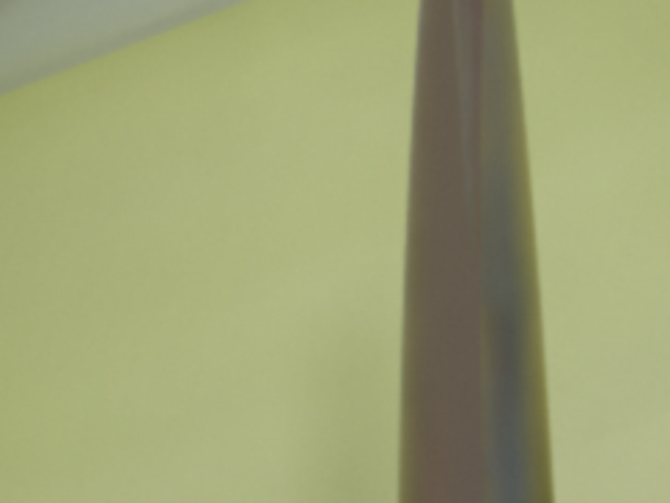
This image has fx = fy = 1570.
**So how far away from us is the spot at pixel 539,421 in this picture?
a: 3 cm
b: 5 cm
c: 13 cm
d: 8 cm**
c: 13 cm

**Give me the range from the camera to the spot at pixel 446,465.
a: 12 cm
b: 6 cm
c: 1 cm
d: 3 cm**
a: 12 cm

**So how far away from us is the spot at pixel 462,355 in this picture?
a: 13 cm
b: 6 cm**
a: 13 cm

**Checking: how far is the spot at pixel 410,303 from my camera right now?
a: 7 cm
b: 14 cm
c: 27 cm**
b: 14 cm

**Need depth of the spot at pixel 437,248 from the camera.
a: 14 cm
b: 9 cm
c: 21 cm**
a: 14 cm

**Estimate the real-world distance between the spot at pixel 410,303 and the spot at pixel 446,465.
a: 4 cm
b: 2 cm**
b: 2 cm

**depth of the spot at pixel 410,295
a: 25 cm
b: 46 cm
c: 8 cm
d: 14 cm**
d: 14 cm

